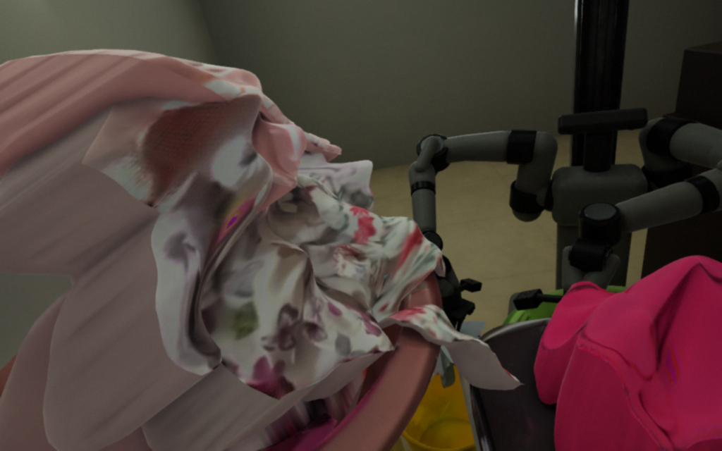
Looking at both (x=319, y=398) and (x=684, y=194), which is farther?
(x=684, y=194)

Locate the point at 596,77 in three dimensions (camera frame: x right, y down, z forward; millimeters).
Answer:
(565, -354, 971)

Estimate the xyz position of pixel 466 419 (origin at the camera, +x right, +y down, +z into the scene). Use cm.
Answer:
(34.4, 63.3, 132.1)

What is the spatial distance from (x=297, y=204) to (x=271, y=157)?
64mm

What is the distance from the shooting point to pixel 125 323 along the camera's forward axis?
19.0 cm

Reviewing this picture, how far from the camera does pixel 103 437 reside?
196 mm

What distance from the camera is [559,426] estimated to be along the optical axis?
35.3 centimetres

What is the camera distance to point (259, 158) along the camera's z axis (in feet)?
0.82

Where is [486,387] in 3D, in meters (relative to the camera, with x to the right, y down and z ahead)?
(0.103, 0.133, 0.334)

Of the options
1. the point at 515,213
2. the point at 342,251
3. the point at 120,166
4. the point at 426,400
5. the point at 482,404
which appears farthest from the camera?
the point at 426,400

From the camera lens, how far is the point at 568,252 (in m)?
0.70

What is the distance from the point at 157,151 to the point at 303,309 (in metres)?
0.13

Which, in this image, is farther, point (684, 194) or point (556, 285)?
point (556, 285)

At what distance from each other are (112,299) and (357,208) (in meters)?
0.22

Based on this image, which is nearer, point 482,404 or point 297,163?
point 297,163

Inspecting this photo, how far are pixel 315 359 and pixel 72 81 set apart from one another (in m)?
0.21

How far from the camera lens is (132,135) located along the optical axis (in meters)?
0.19

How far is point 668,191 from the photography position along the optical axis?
67.1cm

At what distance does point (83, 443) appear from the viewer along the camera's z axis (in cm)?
19.7

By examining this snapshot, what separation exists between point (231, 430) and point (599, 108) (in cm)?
109.7

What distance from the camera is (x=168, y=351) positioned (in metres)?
0.19

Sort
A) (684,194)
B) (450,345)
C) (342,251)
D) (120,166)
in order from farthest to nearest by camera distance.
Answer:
(684,194) > (342,251) > (450,345) > (120,166)

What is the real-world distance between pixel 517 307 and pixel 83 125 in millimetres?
732
